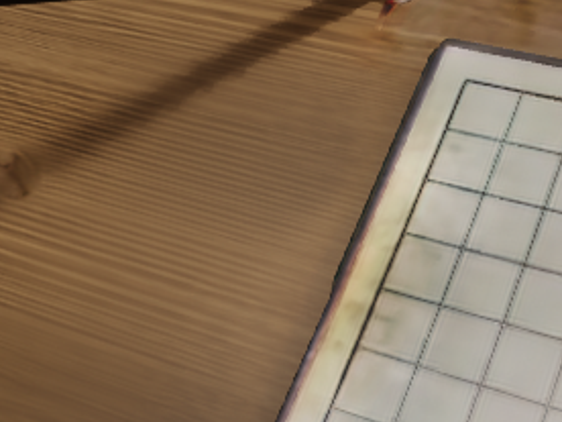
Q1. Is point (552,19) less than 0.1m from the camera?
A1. no

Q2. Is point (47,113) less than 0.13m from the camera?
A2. no

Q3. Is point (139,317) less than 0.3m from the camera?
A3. yes

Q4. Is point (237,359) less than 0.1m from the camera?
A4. no

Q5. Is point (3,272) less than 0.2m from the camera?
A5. no

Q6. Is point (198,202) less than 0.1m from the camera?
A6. no

